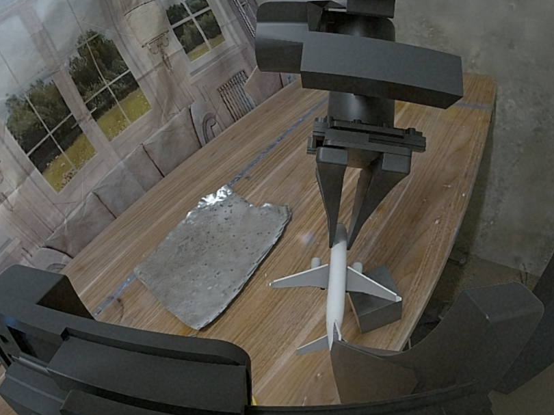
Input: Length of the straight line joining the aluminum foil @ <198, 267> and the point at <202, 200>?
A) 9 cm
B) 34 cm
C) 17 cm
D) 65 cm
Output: C)
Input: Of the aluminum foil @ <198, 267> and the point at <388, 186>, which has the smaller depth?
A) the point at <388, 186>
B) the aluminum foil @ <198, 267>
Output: A)
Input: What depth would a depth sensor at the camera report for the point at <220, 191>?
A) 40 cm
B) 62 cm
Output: B)
